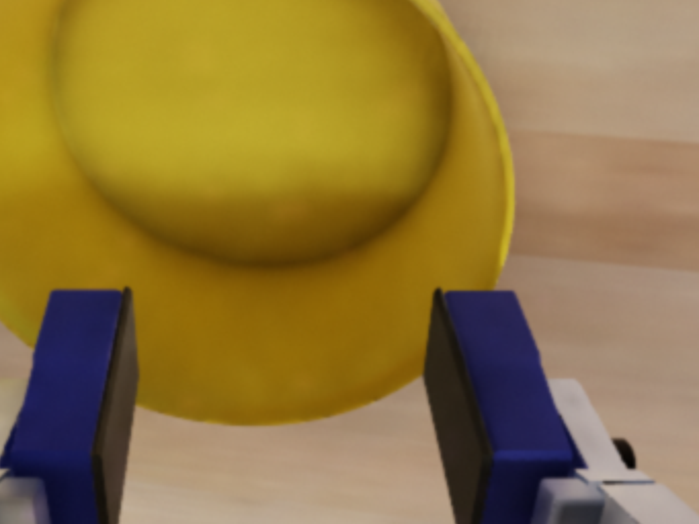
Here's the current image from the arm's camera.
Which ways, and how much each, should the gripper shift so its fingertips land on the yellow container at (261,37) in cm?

left by 0.2 cm, up by 1.4 cm and forward by 8.7 cm

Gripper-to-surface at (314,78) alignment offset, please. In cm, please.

right by 1.0 cm and up by 0.5 cm

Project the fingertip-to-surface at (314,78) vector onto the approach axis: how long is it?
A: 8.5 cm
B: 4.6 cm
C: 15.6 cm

A

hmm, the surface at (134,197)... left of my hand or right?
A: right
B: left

B

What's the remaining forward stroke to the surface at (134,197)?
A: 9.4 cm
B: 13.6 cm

A

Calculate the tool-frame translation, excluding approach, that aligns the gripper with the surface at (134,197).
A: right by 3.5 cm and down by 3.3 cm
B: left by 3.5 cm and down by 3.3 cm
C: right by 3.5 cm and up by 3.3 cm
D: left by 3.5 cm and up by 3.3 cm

B

